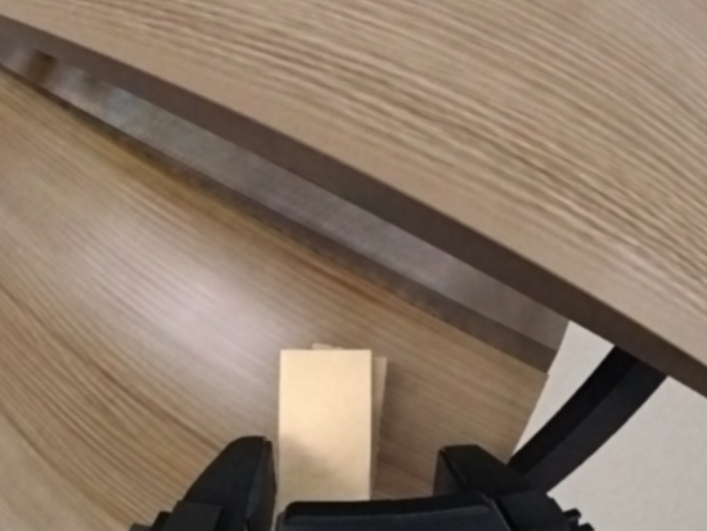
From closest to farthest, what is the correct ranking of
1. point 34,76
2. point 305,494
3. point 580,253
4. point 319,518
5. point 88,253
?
point 319,518 → point 580,253 → point 305,494 → point 88,253 → point 34,76

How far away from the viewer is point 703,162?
7.2 cm

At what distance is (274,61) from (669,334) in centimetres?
9.3

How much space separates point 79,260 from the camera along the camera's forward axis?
0.192 metres

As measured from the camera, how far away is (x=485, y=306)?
0.197m

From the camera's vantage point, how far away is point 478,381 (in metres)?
0.188

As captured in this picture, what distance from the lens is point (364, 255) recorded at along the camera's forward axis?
0.201m

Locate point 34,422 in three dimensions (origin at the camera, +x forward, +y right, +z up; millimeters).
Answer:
(168, -174, -93)

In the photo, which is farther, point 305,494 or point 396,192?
point 305,494

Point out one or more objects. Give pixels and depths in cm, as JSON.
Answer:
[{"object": "wooden block", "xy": [310, 415], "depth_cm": 12.6}]

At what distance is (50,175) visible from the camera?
0.204 m

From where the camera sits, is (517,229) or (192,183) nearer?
(517,229)

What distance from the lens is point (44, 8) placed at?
7.6 centimetres

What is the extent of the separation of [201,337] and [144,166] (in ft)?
0.342

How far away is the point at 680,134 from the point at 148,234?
0.226 m

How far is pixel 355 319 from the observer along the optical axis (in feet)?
0.634

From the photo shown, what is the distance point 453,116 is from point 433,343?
140 millimetres

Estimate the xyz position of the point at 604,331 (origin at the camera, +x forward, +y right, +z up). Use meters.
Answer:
(0.072, 0.051, -0.014)
